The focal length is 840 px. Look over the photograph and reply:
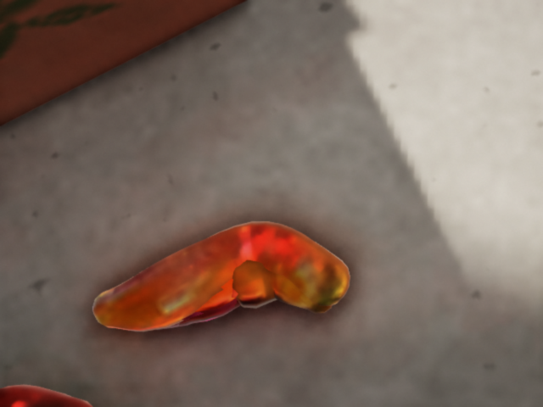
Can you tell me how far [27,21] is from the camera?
299mm

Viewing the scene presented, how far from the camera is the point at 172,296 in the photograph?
316 mm

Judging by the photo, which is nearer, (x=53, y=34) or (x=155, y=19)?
(x=53, y=34)

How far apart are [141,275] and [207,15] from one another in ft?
0.383

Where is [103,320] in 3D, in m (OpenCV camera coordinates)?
(-0.066, 0.046, 0.329)

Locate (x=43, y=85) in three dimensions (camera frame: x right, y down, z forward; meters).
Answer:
(-0.094, -0.049, 0.347)

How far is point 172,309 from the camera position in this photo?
12.48 inches

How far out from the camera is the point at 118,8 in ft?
1.048

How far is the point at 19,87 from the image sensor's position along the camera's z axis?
1.113 feet

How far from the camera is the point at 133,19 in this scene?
33.2cm

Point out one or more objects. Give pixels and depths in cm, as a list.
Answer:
- loose orange-red pepper [193,292]: 31.6 cm

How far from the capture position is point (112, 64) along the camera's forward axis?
1.178 ft

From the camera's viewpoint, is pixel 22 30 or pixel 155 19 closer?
pixel 22 30

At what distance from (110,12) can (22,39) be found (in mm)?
35

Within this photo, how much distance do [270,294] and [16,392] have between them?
13.3cm

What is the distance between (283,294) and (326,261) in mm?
21

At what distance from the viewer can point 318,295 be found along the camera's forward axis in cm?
31.3
